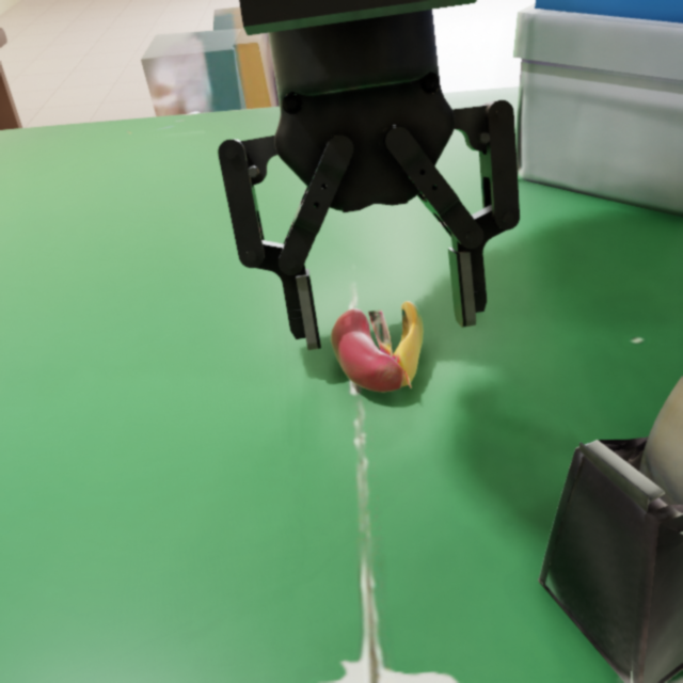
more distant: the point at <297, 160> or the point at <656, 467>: the point at <297, 160>
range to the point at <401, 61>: 33.1 cm
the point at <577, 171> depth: 52.8 cm
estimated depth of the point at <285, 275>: 37.8 cm
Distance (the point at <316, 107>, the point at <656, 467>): 21.1 cm
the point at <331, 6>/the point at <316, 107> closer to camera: the point at <331, 6>
